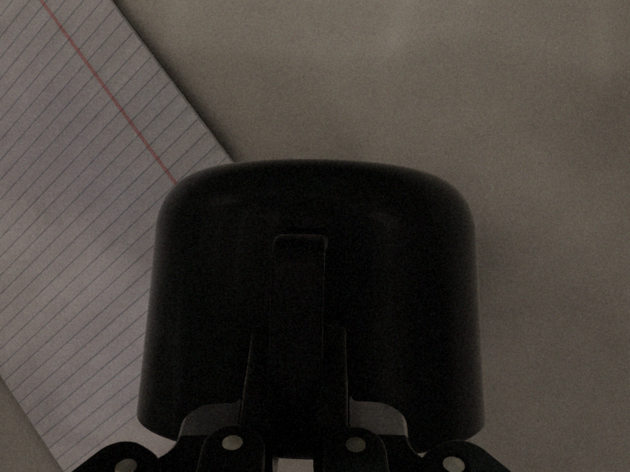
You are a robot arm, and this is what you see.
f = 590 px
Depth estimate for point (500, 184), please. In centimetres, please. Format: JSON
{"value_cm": 27.7}

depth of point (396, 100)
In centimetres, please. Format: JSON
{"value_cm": 28.8}

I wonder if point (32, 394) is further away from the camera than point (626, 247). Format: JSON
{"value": true}

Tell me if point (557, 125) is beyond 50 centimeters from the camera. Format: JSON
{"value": false}

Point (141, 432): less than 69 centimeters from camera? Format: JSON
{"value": true}

